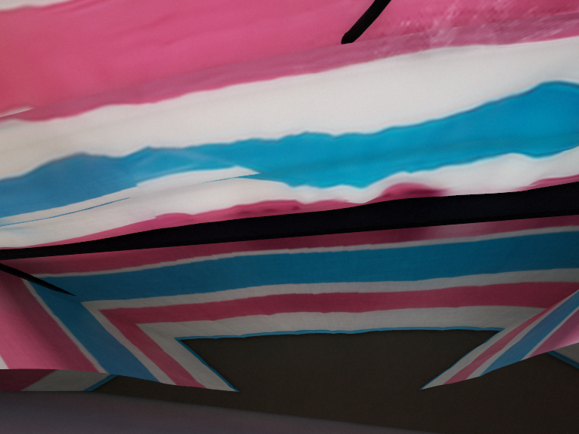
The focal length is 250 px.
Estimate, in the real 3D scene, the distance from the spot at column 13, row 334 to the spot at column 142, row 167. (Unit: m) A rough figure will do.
0.30 metres.

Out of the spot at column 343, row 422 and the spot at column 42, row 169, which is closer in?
The spot at column 42, row 169.

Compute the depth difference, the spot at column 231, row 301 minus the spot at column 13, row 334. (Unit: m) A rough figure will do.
0.29 metres.

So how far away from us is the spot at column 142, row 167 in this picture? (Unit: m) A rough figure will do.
0.30 metres.

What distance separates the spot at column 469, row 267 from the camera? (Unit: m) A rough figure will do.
0.48 metres.

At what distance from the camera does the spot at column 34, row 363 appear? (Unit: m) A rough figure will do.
0.33 metres.

